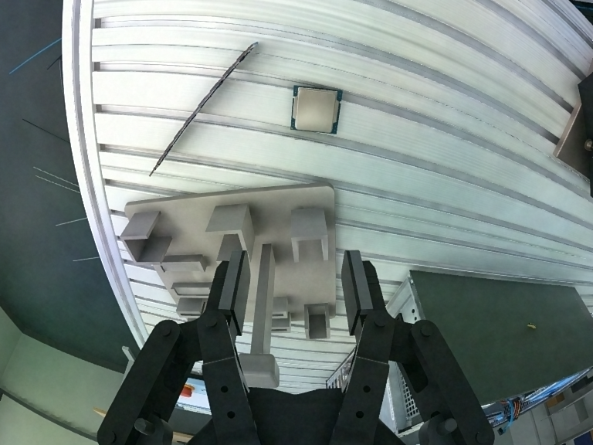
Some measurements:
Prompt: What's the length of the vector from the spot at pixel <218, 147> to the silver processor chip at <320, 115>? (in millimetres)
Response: Roughly 90mm

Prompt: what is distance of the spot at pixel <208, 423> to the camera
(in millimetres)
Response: Roughly 75mm

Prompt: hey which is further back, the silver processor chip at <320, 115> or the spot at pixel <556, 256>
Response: The spot at pixel <556, 256>

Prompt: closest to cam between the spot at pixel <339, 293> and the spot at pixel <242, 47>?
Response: The spot at pixel <242, 47>

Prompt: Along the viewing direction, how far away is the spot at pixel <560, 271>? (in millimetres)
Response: Roughly 347mm

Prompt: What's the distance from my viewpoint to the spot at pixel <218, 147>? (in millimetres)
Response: Roughly 233mm

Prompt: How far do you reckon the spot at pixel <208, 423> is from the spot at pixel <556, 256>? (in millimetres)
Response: Roughly 504mm

